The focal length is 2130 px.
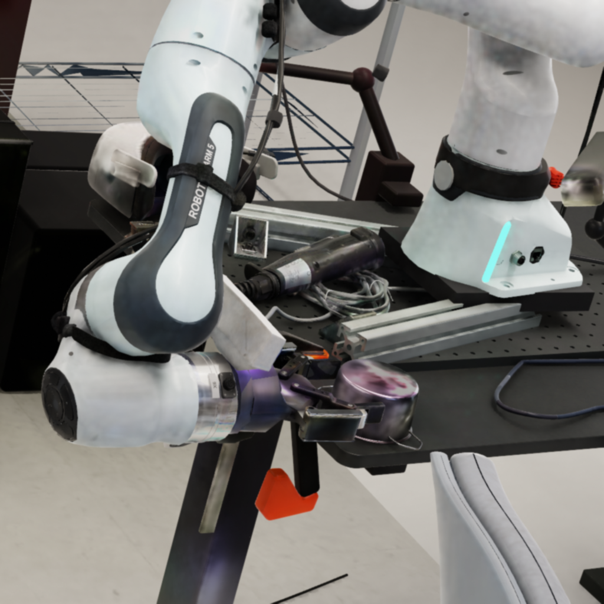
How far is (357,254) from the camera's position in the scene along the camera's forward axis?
8.017ft

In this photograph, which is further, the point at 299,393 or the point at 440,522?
the point at 299,393

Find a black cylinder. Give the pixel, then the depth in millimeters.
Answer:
(265, 284), 2368 millimeters

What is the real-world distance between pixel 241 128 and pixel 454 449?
42.0cm

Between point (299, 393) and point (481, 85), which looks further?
point (481, 85)

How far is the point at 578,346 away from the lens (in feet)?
8.196

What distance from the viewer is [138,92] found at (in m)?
2.092

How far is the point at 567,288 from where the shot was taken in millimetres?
2508

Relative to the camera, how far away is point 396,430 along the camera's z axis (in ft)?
7.114

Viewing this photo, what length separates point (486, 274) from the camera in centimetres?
243.4

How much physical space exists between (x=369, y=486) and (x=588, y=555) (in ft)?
1.252

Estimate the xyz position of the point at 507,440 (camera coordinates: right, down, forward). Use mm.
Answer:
(217, 146, 2249)

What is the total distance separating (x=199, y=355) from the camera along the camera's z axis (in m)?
2.058

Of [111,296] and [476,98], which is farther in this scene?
[476,98]

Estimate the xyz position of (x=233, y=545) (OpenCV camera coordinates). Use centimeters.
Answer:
(-7.9, 28.4, 248.9)

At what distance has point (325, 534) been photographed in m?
3.388

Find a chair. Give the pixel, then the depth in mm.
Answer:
(471, 527), 1406 mm

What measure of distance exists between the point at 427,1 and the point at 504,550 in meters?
1.001

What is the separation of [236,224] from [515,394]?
1.275 ft

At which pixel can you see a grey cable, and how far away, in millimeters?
(378, 283), 2434 millimeters
